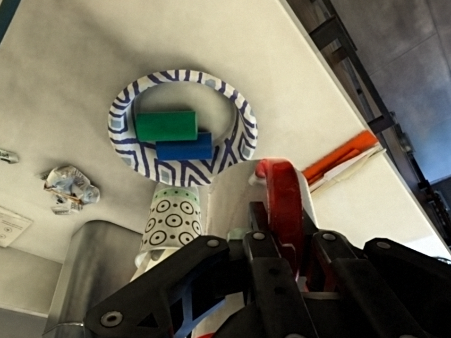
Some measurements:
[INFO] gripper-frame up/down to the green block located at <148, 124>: Up: 2.5 cm
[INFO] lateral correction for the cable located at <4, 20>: Left
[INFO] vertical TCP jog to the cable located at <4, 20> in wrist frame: Up: 10.4 cm
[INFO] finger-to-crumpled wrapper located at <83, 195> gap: 30.9 cm
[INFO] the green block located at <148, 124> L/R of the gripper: Left
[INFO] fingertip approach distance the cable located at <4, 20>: 8.3 cm
